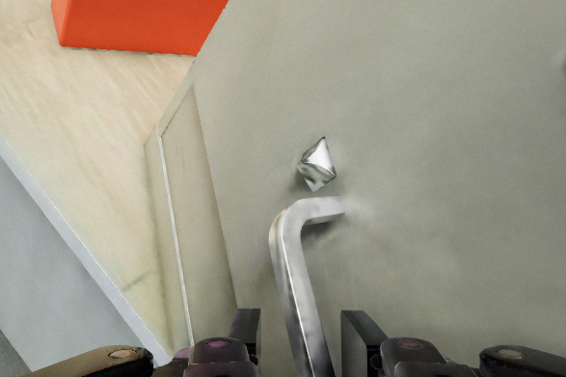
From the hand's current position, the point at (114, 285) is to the left.
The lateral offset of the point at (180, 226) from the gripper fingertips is 7 cm left.
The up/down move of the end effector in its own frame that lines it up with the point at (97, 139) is 10 cm up.
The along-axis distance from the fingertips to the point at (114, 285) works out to 19 cm.
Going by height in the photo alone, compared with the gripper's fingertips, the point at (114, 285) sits higher.
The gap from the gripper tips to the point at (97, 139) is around 29 cm.
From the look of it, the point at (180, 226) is 32 cm from the camera.
